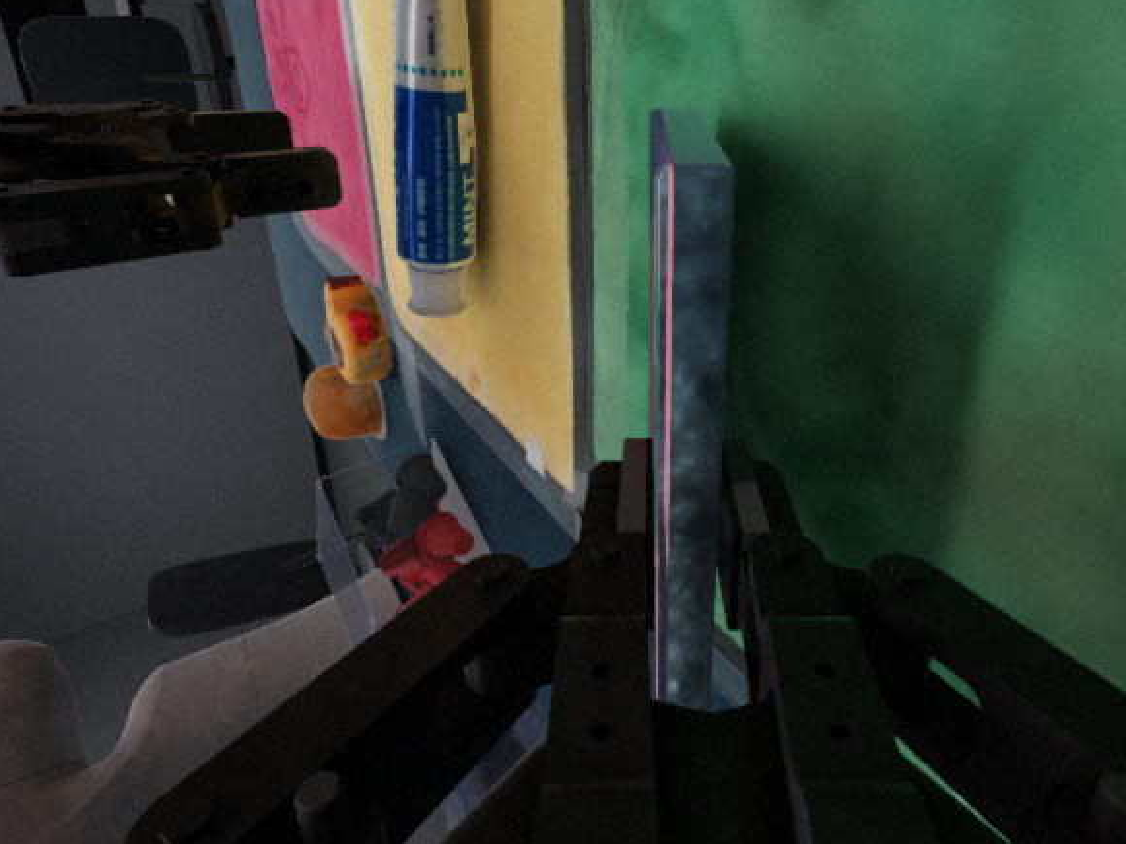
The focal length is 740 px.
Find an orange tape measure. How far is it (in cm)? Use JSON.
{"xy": [371, 350], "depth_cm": 56.7}
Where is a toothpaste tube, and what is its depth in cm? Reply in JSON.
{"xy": [428, 24], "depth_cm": 29.8}
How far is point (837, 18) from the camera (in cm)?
16.5
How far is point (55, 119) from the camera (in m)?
0.270
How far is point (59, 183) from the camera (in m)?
0.221
